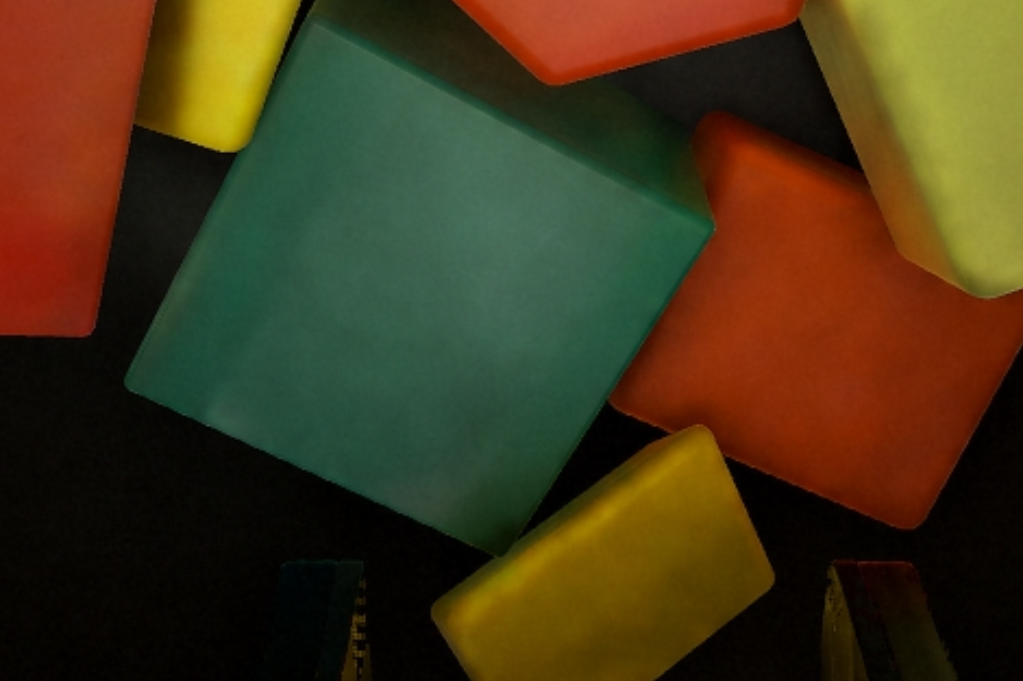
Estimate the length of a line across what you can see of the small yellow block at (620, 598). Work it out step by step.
Physical size ≈ 1.7 cm
Opposite edges: (557, 512), (670, 666)
Size in pixels = √((670 - 557)² + (666 - 512)²) = 191 px
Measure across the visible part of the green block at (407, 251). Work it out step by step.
Physical size ≈ 3.8 cm
Opposite edges: (233, 163), (629, 363)
Size in pixels = √((629 - 233)² + (363 - 163)²) = 444 px
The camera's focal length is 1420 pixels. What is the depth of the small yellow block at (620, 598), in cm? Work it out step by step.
Depth = focal length × physical size / size in pixels = 1420 × 1.7 / 191 = 12.6 cm
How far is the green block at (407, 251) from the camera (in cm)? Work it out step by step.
Depth = focal length × physical size / size in pixels = 1420 × 3.8 / 444 = 12.2 cm
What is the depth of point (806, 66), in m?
0.141
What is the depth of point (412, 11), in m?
0.126
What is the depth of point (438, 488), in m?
0.128
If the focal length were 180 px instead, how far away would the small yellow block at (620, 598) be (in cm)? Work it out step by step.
Depth = focal length × physical size / size in pixels = 180 × 1.7 / 191 = 1.6 cm
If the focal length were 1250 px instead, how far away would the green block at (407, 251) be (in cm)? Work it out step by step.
Depth = focal length × physical size / size in pixels = 1250 × 3.8 / 444 = 10.7 cm
